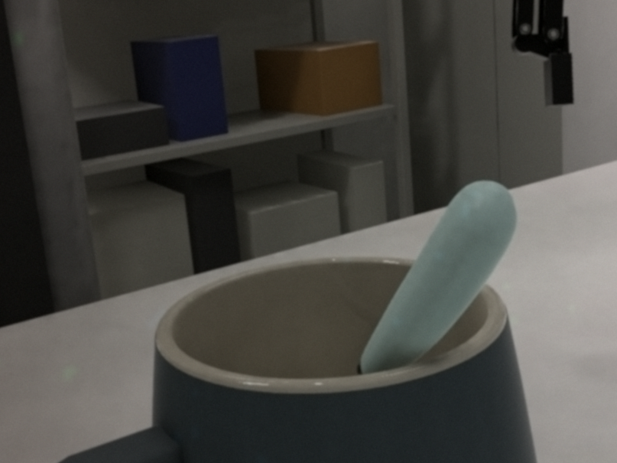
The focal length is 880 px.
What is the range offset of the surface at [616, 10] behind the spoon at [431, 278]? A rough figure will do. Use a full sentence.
How much farther the surface at [616, 10] is than the spoon at [431, 278] from the camera: 27 inches.
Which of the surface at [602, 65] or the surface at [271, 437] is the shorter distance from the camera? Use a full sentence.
Weighing the surface at [602, 65] against the surface at [271, 437] for camera distance, the nearer is the surface at [271, 437].
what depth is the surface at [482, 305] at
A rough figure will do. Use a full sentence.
The z-distance from the camera to the surface at [482, 305] is 8 inches.
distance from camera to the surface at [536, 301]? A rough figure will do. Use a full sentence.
Looking through the camera, the surface at [536, 301] is about 17 inches away.
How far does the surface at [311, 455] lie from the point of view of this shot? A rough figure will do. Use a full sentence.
The surface at [311, 455] is at a depth of 6 inches.
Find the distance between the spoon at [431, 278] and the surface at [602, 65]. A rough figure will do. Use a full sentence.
The actual distance between the spoon at [431, 278] and the surface at [602, 65] is close to 30 inches.
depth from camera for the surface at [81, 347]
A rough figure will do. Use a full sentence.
Measured from the camera, the surface at [81, 347] is 16 inches away.
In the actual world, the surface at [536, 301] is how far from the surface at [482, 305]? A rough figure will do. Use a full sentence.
The segment joining the surface at [536, 301] and the surface at [482, 305] has a length of 9 inches.
